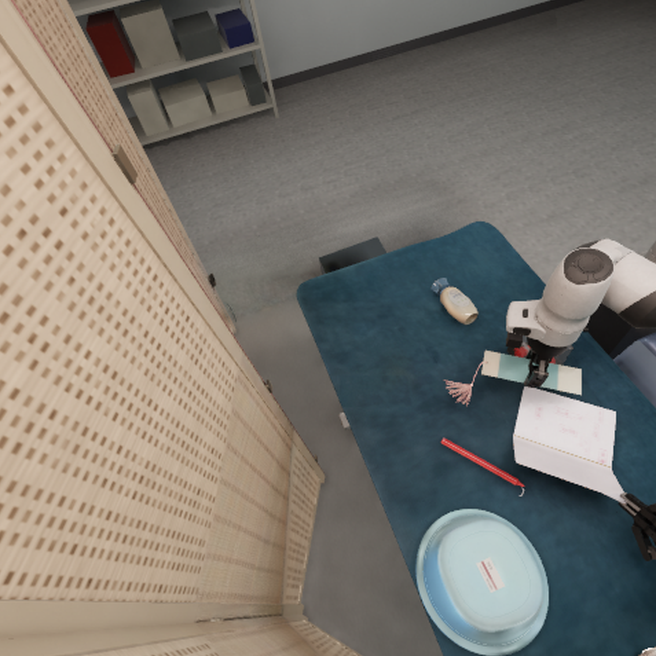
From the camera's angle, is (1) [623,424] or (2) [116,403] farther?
(1) [623,424]

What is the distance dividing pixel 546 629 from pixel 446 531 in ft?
0.789

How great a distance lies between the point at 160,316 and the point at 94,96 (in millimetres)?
908

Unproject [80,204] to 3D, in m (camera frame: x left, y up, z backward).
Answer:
(0.267, 0.133, -0.452)

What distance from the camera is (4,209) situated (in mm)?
373

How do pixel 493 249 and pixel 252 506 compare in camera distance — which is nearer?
pixel 252 506

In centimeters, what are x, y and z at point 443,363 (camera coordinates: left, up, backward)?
(-31.0, -9.7, -110.9)

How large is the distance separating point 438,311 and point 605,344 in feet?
1.815

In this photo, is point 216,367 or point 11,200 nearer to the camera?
point 11,200

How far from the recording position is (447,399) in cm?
104.9

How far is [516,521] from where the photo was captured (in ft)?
2.858

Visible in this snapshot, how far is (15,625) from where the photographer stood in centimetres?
39.5

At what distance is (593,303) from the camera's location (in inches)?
26.23

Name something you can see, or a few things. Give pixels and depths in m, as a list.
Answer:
- red candle [462,451]: 0.955 m
- bookmark [520,366]: 0.939 m
- booklet [564,439]: 0.951 m
- cream sauce bottle [460,311]: 1.148 m

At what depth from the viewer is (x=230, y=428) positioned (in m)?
0.831

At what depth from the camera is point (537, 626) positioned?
0.761 metres

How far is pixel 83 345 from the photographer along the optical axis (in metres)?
0.465

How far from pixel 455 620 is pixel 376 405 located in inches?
18.69
